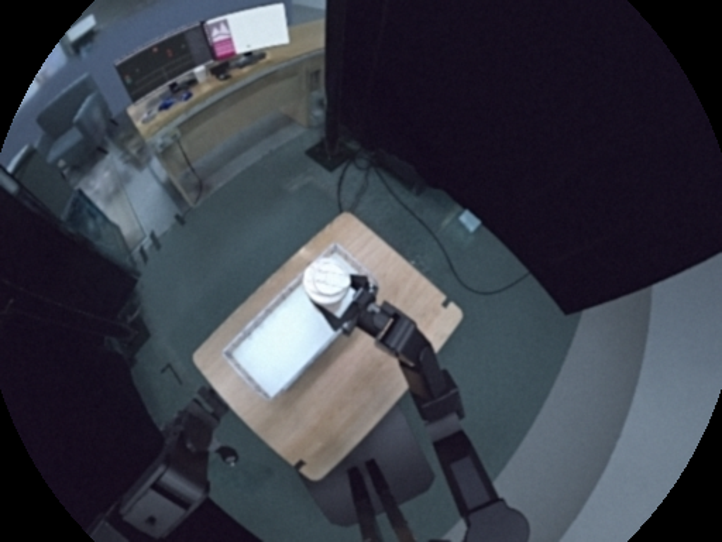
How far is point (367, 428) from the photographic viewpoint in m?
0.742

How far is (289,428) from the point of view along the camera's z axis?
0.713 m

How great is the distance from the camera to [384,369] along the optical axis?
815 mm

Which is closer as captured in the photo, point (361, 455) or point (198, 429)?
point (198, 429)

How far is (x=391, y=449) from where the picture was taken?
107.0 cm

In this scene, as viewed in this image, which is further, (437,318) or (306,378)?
(437,318)

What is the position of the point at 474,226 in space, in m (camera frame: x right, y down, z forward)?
(0.859, -0.336, 1.834)

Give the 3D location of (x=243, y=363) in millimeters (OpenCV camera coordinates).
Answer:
(-294, 231, 580)

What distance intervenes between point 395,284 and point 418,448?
871 millimetres

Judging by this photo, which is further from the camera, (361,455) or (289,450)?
(361,455)

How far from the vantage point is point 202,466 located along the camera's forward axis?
0.245 m

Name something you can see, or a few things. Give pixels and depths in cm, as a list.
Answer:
- lidded bottle (333, 287): 43.2 cm
- dark panel (384, 164): 180.5 cm

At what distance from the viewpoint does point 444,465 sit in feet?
1.431

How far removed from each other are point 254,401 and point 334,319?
53.0 centimetres

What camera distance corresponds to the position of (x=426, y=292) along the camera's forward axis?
920 mm

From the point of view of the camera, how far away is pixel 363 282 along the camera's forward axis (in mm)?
477

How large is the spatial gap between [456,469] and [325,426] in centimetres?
45.6

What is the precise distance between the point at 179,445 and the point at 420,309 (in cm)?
80.7
